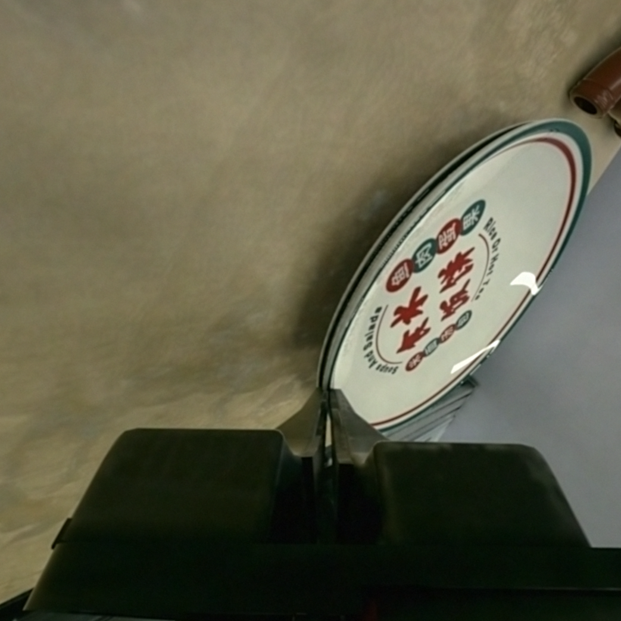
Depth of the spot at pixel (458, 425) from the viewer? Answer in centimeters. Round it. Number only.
46

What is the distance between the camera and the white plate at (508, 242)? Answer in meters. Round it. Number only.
0.19

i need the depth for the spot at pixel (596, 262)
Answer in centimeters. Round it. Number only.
31

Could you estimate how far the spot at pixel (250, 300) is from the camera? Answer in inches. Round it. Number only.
5

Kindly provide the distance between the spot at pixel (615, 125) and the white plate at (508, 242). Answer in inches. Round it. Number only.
4

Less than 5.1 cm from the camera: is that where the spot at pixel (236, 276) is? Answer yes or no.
no

